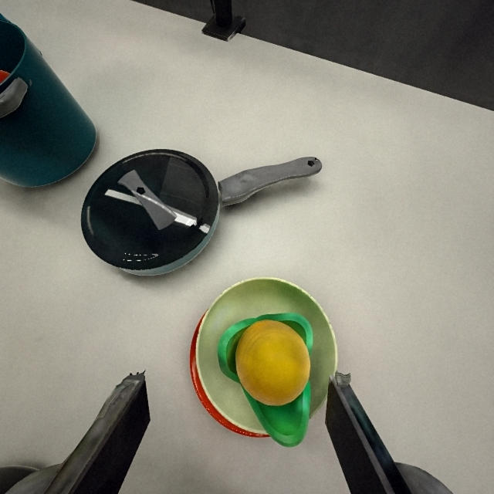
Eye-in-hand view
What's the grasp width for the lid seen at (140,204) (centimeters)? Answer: 11.3 cm
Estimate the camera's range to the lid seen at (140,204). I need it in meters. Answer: 0.159 m
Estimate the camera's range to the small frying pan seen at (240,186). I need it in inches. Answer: 7.1 in
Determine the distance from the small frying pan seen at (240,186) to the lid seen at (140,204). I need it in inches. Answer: 3.3 in
